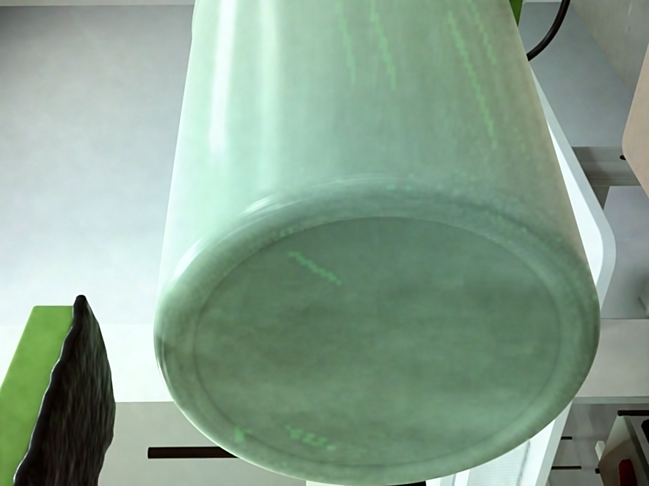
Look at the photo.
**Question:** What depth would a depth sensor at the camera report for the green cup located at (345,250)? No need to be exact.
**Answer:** 0.10 metres

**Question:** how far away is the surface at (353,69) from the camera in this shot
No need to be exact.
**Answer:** 0.11 metres

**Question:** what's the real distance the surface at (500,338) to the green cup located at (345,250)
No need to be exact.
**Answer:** 0.03 metres

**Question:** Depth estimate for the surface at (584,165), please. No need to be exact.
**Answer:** 1.15 metres

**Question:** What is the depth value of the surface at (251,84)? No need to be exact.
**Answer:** 0.12 metres

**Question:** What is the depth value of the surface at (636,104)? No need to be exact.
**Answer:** 0.82 metres

